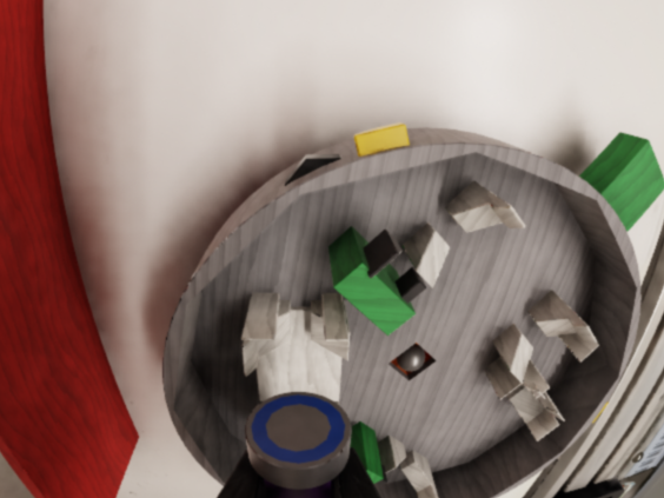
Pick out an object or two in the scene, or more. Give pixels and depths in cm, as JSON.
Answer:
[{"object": "short purple cylinder", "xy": [298, 437], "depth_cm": 7.6}, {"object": "housing", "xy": [336, 294], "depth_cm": 11.7}]

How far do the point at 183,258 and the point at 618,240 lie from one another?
0.443ft

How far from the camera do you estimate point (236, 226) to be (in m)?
0.086

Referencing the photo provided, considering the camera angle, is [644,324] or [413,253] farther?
[644,324]

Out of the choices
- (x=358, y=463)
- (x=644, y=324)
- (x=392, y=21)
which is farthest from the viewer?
(x=644, y=324)

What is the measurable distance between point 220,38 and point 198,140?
3.2cm

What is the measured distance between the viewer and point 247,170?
0.393 feet

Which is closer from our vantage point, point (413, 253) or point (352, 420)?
point (413, 253)

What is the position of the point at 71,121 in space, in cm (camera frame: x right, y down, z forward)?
(-8.6, -4.1, 10.9)

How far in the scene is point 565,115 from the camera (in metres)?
0.119

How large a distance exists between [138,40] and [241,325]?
94 mm

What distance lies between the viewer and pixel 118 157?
11.5 cm

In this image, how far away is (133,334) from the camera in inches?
5.60

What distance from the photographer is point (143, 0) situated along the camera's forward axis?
96 mm

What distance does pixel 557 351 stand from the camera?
0.446ft

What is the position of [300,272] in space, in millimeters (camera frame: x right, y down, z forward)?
(-9, 7, 115)

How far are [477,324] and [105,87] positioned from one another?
0.143m

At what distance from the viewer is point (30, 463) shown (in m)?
0.086
